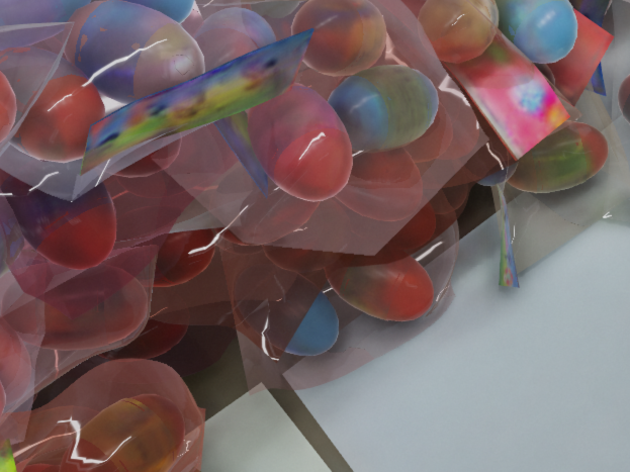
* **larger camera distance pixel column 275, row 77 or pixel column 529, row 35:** pixel column 529, row 35
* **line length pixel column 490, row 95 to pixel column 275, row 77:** 11.2 cm
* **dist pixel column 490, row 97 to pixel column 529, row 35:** 2.7 cm
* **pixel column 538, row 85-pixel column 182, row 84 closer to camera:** pixel column 182, row 84
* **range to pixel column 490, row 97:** 40.2 cm
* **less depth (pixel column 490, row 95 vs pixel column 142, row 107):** pixel column 142, row 107
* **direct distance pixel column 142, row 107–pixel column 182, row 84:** 1.2 cm
